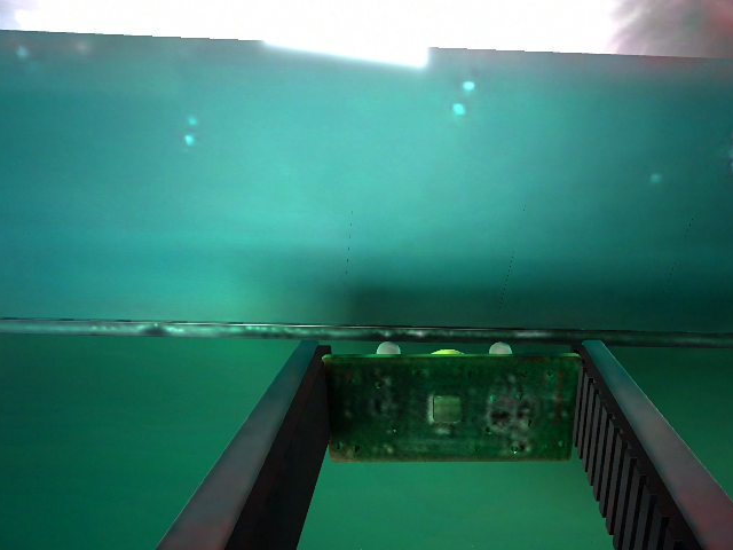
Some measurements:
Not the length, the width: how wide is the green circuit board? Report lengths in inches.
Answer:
1.0 inches
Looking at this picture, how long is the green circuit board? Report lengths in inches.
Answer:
2.2 inches
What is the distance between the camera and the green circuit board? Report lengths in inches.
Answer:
4.7 inches
